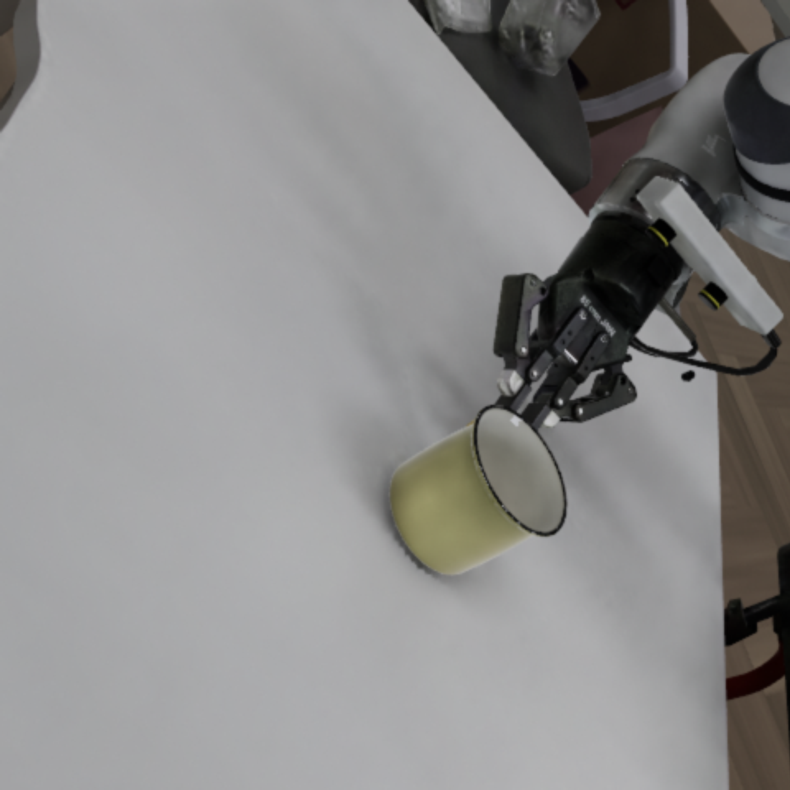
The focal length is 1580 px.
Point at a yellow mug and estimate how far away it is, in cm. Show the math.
Pixel: (469, 502)
Endpoints: (398, 531), (552, 454)
Apparent span = sqrt((552 - 398)**2 + (531 - 454)**2) = 172 px
True span ~ 12.2 cm
Distance = focal length * true span / apparent span = 1580 * 12.2 / 172 = 112.1 cm
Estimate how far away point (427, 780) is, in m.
0.96
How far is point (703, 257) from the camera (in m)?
1.08
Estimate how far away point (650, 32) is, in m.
2.91
